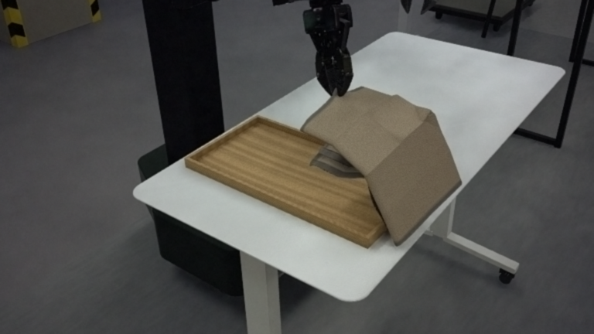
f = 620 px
> What's the distance to the brown towel near (401, 192) from the camera position? Give it in m. Digits only.
1.16
> The wooden tray near (373, 236) is it farther from camera than pixel (211, 107)? Return a boolean.
False
> In this picture, how far from the camera is pixel (573, 267)? Give it in m. Digits only.
2.30
> Which of pixel (62, 207) or pixel (175, 110) is the shorter distance from the camera?
pixel (175, 110)
